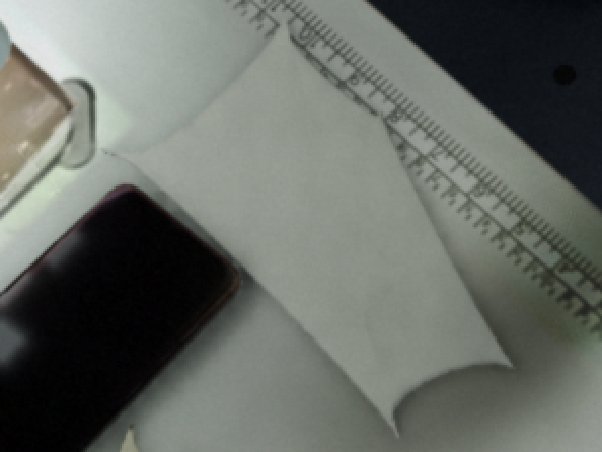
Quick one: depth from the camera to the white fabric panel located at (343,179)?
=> About 1.86 m.
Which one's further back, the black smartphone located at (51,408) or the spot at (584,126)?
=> Looks like the spot at (584,126).
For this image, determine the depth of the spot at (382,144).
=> 1.86 m, roughly.
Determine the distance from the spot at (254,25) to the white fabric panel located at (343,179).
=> 0.09 m
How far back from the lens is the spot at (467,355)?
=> 1.83 m or so.
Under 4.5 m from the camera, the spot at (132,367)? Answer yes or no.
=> Yes
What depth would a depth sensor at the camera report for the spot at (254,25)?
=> It's 1.89 m away.
